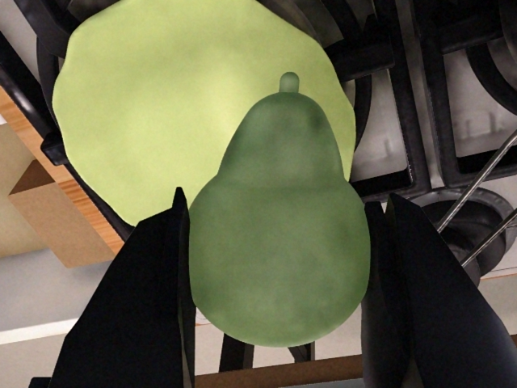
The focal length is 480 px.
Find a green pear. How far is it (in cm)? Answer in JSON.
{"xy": [256, 213], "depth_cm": 8.7}
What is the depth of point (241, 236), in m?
0.086
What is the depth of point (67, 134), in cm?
16.0
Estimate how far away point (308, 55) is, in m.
0.135
